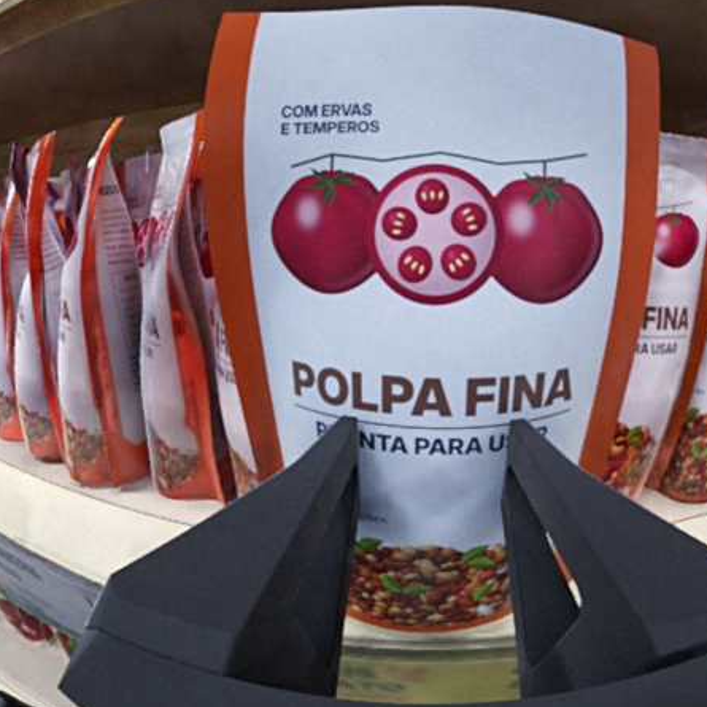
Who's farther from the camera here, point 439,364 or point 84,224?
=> Point 84,224.
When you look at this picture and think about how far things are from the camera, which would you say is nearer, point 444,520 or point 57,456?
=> Point 444,520.
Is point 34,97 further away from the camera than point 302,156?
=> Yes.
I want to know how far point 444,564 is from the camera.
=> 0.108 m.
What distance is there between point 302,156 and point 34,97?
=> 0.775 m.
